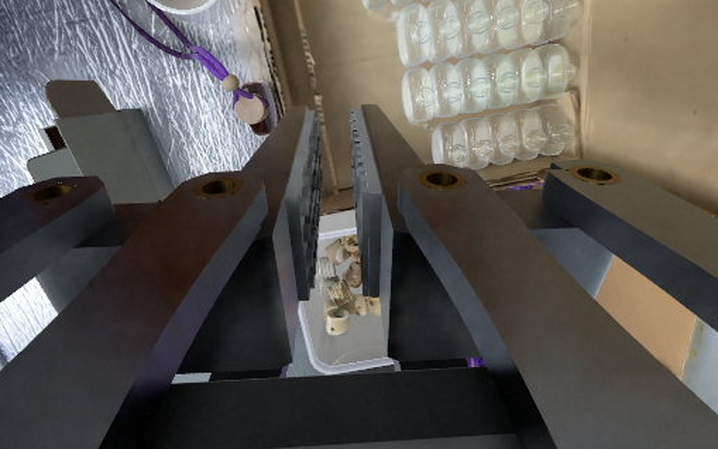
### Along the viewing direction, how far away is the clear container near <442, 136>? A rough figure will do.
Relative to the camera, the clear container near <442, 136> sits at a depth of 11 in.

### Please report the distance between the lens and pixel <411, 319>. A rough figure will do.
The distance between the lens and pixel <411, 319> is 2 in.

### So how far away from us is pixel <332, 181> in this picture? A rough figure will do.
Measured from the camera, pixel <332, 181> is 12 in away.

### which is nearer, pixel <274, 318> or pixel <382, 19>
Comparing how far pixel <274, 318> and pixel <382, 19> are from the camera, the nearer is pixel <274, 318>.

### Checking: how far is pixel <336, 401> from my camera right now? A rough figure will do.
Pixel <336, 401> is at a depth of 1 in.

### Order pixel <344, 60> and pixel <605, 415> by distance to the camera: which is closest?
Between pixel <605, 415> and pixel <344, 60>, the nearer to the camera turns out to be pixel <605, 415>.

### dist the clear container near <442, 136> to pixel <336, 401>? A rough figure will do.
The distance of the clear container near <442, 136> from pixel <336, 401> is about 10 in.

